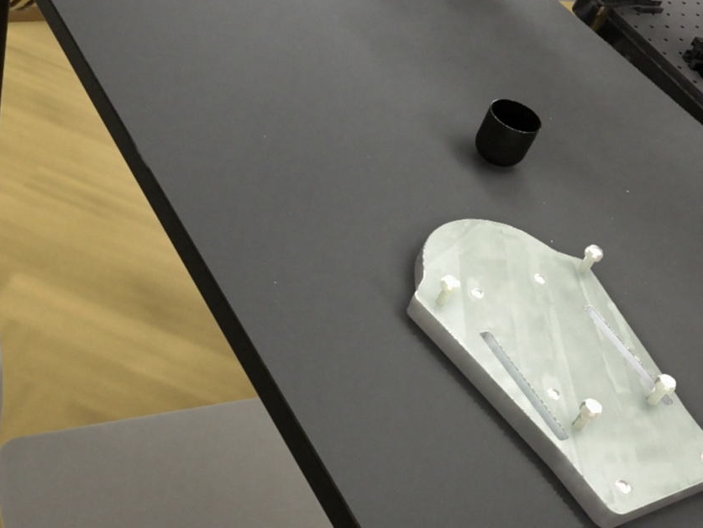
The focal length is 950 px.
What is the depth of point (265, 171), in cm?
84.3
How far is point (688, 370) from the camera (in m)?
0.793
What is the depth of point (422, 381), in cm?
70.7
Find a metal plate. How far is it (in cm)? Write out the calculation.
Location: (614, 413)
Edges: (450, 221), (694, 493)
Apparent size = sqrt((694 - 450)^2 + (493 - 221)^2) = 365 px
Physical size: about 27.9 cm
Distance = focal length * physical size / apparent size = 950 * 27.9 / 365 = 72.6 cm
